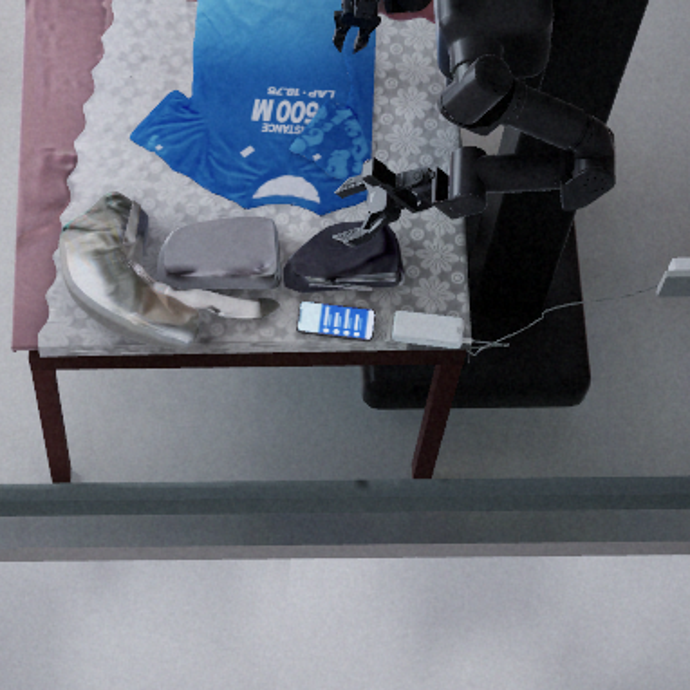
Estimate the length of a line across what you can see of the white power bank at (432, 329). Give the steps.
Actual size ≈ 14.8 cm
Endpoints: (394, 325), (462, 333)
Size in the image = sqrt((462 - 394)^2 + (333 - 325)^2) = 68 px
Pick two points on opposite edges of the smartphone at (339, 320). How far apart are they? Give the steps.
Actual size ≈ 16.6 cm
Endpoints: (298, 316), (373, 325)
Size in the image = sqrt((373 - 298)^2 + (325 - 316)^2) = 76 px
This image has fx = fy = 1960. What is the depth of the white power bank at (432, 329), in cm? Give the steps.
Distance from the camera = focal length * actual size / size in the image = 1960 * 14.8 / 68 = 426.6 cm
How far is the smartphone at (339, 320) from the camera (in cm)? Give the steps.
Distance from the camera = focal length * actual size / size in the image = 1960 * 16.6 / 76 = 428.1 cm
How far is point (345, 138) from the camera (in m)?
4.480
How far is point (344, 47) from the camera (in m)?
4.579
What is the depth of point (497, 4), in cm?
375.4
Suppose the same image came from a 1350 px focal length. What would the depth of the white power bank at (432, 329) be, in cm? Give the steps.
Distance from the camera = focal length * actual size / size in the image = 1350 * 14.8 / 68 = 293.8 cm
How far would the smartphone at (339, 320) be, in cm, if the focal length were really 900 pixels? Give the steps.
Distance from the camera = focal length * actual size / size in the image = 900 * 16.6 / 76 = 196.6 cm
